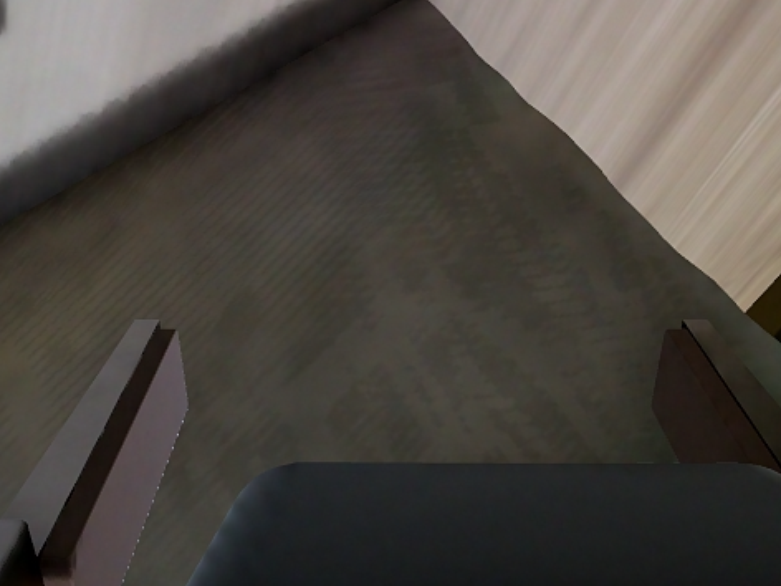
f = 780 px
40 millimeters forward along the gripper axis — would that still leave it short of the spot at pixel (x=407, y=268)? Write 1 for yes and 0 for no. 1
